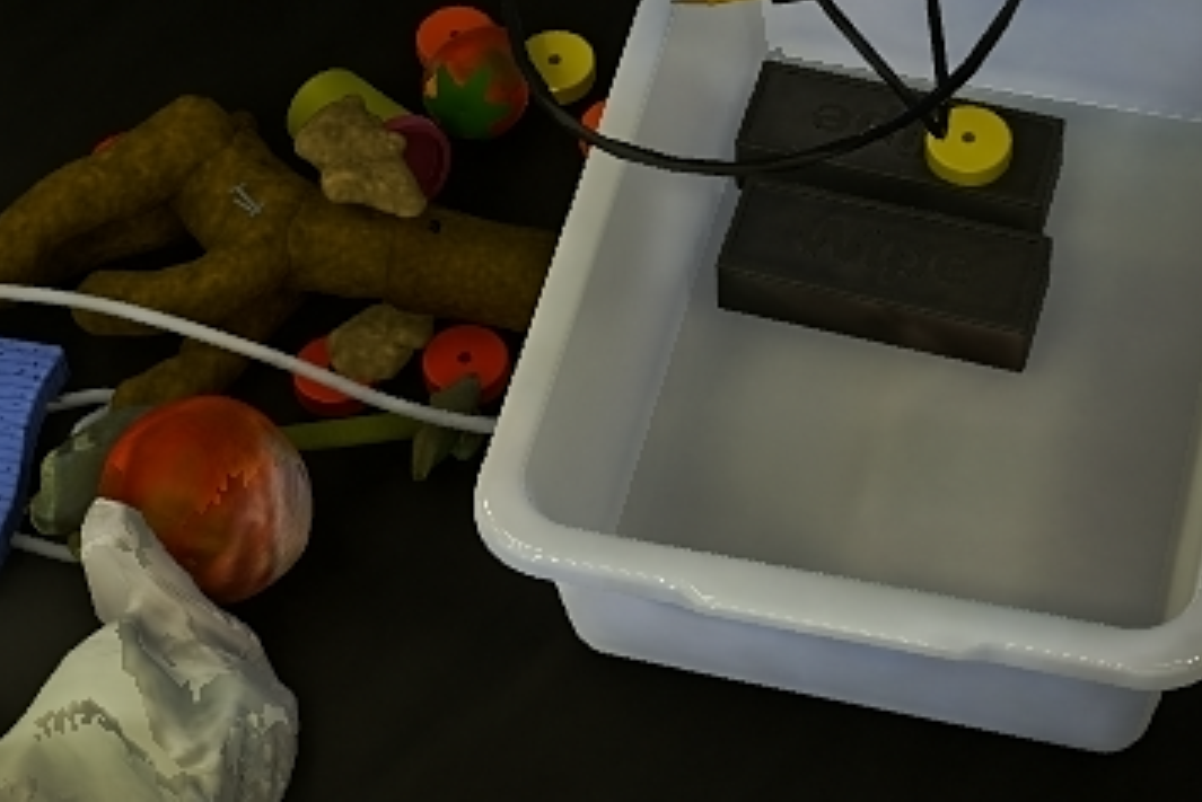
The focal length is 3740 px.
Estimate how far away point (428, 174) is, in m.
1.525
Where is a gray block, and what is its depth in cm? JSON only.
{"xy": [912, 275], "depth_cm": 145.0}
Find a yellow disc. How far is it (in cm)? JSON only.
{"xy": [976, 150], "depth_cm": 147.4}
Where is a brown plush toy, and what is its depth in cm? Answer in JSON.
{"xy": [272, 252], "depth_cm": 146.0}
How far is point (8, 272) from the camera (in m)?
1.463
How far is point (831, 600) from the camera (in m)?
1.264
